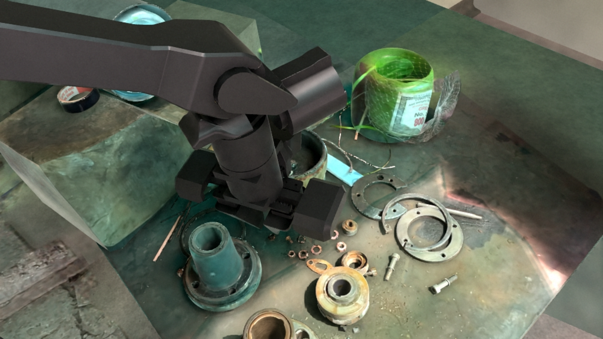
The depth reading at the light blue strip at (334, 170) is 63.3 centimetres.
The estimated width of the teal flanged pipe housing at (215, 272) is 9.2 centimetres.
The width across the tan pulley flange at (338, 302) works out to 5.7 centimetres.
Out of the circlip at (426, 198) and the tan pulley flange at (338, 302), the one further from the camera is the circlip.
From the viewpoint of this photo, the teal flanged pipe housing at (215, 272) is 47.4 centimetres away.
